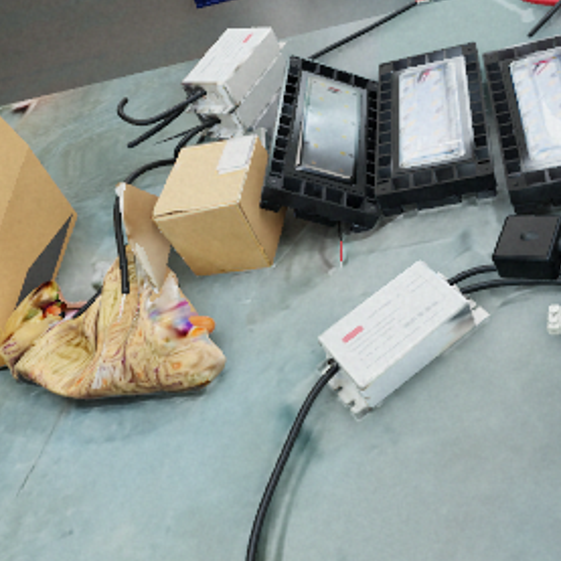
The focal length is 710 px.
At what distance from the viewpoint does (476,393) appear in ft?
1.968

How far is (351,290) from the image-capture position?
0.727 metres

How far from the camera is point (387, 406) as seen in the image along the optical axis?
627 mm

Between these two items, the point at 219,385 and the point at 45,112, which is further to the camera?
the point at 45,112

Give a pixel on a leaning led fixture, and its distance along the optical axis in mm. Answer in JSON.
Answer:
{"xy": [327, 104], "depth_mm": 843}

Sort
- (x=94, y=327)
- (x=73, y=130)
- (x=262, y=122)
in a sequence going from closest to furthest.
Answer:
(x=94, y=327) < (x=262, y=122) < (x=73, y=130)

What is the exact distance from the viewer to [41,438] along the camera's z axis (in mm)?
762

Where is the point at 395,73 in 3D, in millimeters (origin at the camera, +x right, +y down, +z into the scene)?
(146, -262, 872)

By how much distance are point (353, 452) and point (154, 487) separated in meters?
0.186

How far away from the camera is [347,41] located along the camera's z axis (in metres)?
1.031

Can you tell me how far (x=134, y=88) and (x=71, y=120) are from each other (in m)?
0.113

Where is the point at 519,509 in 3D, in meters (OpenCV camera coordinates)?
(0.179, 0.170, 0.528)

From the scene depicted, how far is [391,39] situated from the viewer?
3.290 feet

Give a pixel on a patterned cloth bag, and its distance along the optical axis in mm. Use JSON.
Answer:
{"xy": [88, 369], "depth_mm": 761}

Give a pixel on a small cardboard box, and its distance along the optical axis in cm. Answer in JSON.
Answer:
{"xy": [219, 195], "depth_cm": 73.9}

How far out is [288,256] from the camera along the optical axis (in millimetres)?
794

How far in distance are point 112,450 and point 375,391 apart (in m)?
0.267

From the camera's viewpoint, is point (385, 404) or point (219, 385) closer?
point (385, 404)

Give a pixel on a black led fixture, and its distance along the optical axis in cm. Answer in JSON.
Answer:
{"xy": [422, 163], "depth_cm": 74.7}

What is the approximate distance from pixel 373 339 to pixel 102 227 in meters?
0.471

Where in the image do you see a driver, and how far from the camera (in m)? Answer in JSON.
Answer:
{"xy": [213, 79], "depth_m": 0.879}

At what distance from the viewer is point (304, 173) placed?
2.506 feet
